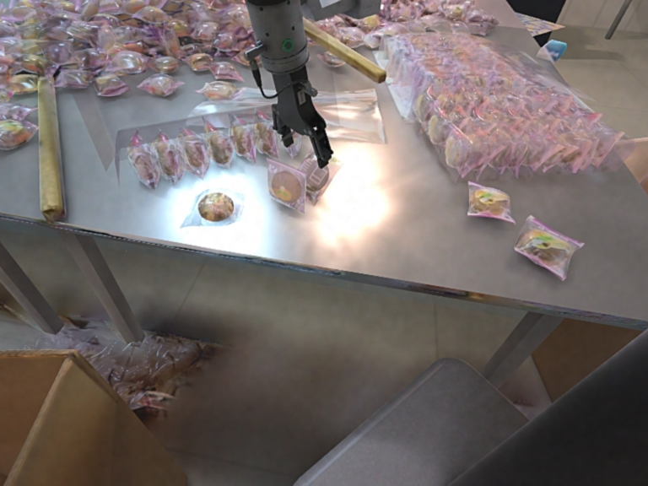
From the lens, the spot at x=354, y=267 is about 51.6 cm away.
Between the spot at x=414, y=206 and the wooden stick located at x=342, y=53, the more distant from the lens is the wooden stick located at x=342, y=53.
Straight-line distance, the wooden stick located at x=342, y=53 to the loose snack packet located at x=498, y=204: 58.4 cm.
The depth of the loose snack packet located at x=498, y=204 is 58.9 cm.
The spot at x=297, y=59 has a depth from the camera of 42.7 cm.
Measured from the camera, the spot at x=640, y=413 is 25.1 cm away.
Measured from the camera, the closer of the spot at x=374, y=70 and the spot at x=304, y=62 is the spot at x=304, y=62.
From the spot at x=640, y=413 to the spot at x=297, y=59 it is 43.9 cm.
